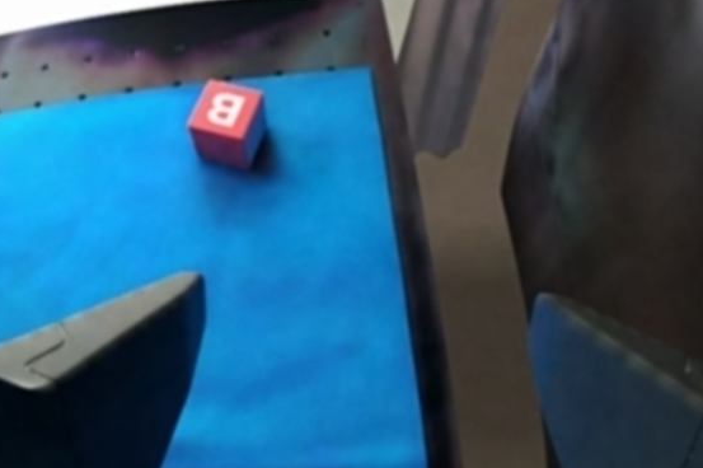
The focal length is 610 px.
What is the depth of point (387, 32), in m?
0.355
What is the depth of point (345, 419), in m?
0.267
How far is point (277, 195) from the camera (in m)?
0.308
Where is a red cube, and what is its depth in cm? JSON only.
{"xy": [235, 140], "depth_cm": 28.8}
